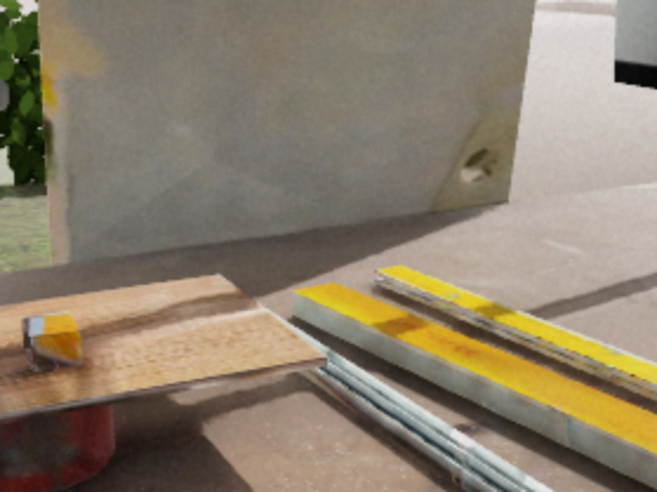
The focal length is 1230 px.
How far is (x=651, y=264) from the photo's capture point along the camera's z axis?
136.7 cm

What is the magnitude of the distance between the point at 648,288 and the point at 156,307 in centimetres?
55.1

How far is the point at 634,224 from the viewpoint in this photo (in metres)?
1.538

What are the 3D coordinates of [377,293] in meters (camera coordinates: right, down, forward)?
(0.050, 0.049, 1.301)

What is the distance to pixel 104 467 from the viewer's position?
35.11 inches

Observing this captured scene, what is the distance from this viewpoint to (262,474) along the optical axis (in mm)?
878

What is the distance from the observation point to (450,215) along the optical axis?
162.2 cm

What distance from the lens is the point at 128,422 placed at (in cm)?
97.3

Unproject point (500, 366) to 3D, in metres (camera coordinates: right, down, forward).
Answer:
(0.136, 0.096, 1.004)

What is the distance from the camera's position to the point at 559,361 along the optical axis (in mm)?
1090

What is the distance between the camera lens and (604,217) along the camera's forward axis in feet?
5.175

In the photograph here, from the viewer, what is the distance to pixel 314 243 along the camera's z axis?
4.949 ft

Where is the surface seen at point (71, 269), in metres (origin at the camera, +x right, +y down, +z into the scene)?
(-0.301, 0.028, 1.423)
